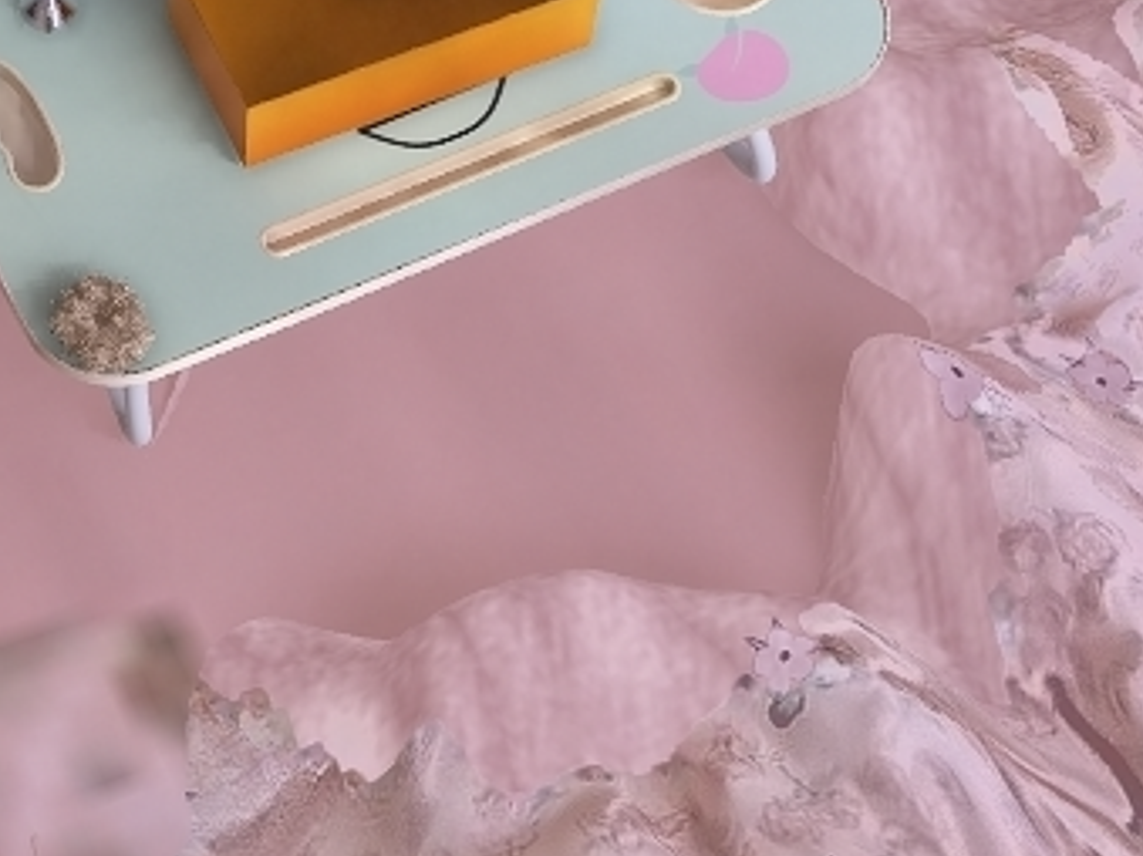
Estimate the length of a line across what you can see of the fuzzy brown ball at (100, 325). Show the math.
Physical size ≈ 6.4 cm
Opposite edges: (79, 283), (124, 373)
Apparent size = sqrt((124 - 79)^2 + (373 - 283)^2) = 101 px
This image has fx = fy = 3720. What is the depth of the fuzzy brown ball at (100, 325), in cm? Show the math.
Depth = focal length * physical size / apparent size = 3720 * 6.4 / 101 = 235.7 cm
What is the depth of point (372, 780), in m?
2.306
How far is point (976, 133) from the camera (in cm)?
256.2
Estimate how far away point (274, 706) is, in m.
2.361
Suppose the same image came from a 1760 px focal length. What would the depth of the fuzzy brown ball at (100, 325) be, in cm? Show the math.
Depth = focal length * physical size / apparent size = 1760 * 6.4 / 101 = 111.5 cm
